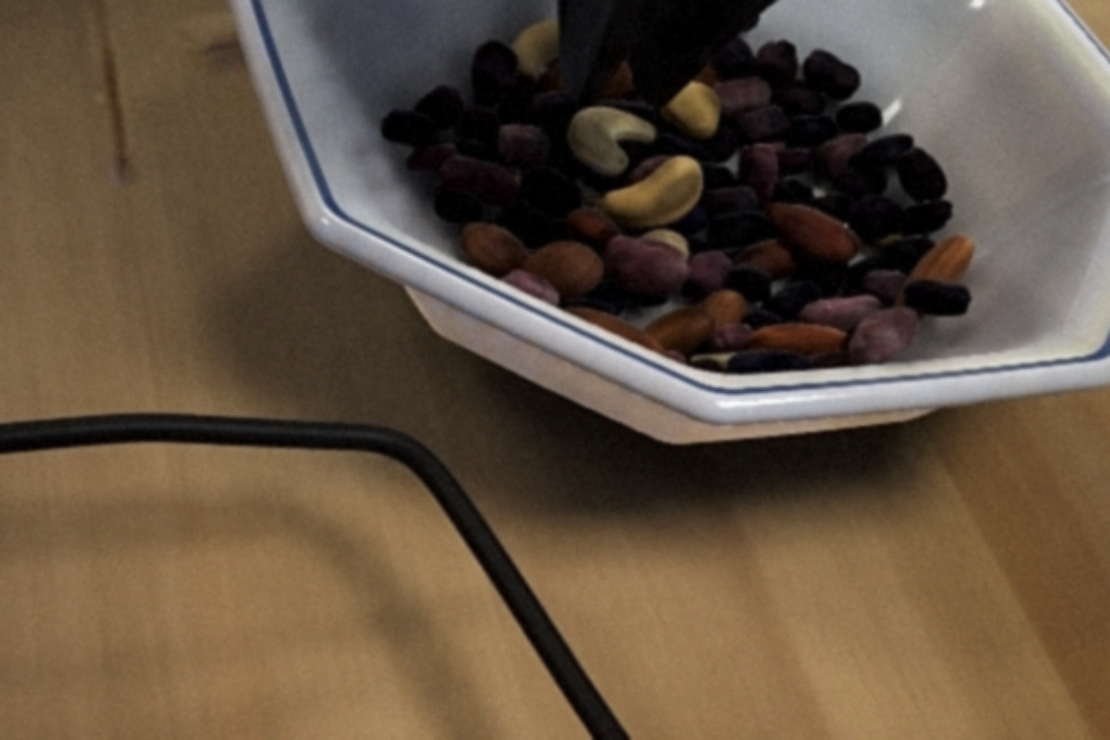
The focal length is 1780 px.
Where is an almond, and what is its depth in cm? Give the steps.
Position in the image: (815, 240)
Opposite edges: (767, 210), (856, 255)
Size in the image = sqrt((856 - 767)^2 + (255 - 210)^2) = 100 px
True size ≈ 2.0 cm
Distance from the camera = focal length * true size / size in the image = 1780 * 2.0 / 100 = 35.6 cm
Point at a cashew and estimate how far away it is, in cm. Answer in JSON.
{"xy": [604, 157], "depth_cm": 33.7}
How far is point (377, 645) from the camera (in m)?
0.269
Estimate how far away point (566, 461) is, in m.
0.306
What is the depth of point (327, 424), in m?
0.256
